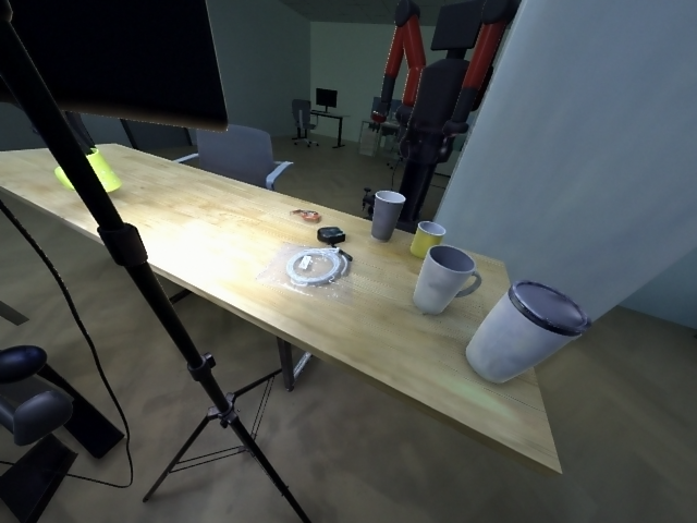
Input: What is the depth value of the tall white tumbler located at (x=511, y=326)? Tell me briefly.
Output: It's roughly 0.277m from the lens.
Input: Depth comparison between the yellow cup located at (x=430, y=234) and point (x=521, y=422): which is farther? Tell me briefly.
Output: The yellow cup located at (x=430, y=234) is the farther one.
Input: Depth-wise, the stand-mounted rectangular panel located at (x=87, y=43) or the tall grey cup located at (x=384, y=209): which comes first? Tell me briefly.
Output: The stand-mounted rectangular panel is nearer.
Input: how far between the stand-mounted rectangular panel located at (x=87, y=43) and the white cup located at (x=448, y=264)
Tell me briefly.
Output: Approximately 0.512m.
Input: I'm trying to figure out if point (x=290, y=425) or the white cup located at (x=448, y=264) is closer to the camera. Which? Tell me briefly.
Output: The white cup located at (x=448, y=264) is closer.
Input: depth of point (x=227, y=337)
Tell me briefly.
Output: Approximately 1.078m.
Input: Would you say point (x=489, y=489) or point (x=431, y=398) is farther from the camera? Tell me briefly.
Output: Point (x=489, y=489).
